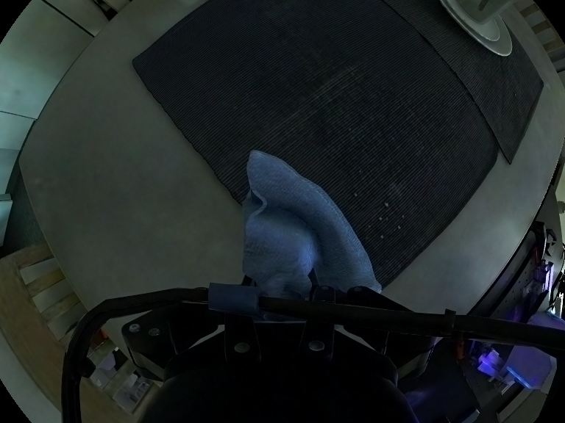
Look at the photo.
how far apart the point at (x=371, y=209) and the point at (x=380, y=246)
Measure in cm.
Estimated: 4.3 cm.
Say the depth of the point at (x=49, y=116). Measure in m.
It's 0.220 m away.
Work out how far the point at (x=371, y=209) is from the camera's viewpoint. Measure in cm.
Somewhere near 22.8 cm.
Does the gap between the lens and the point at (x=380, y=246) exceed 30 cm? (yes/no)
no
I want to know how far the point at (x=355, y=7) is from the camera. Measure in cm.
Estimated at 20.2 cm.
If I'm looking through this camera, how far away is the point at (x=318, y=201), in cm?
Roughly 14.9 cm from the viewpoint.
